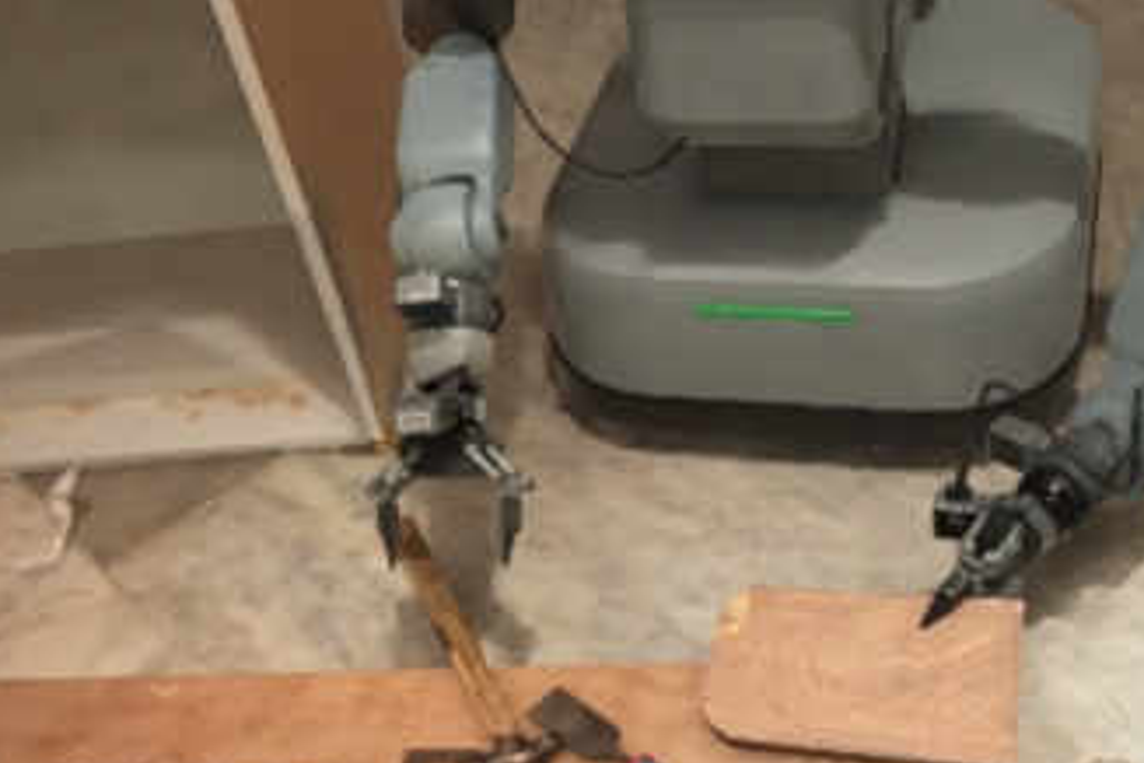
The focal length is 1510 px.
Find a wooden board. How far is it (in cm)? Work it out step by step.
Location: (876, 670)
Endpoints: (707, 672), (1017, 690)
Apparent size = √((1017 - 707)² + (690 - 672)²) = 311 px
Real size ≈ 25.1 cm
Depth = focal length · real size / apparent size = 1510 · 25.1 / 311 = 121.9 cm
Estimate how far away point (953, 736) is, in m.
1.186
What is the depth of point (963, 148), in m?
1.535
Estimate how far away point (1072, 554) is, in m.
1.493
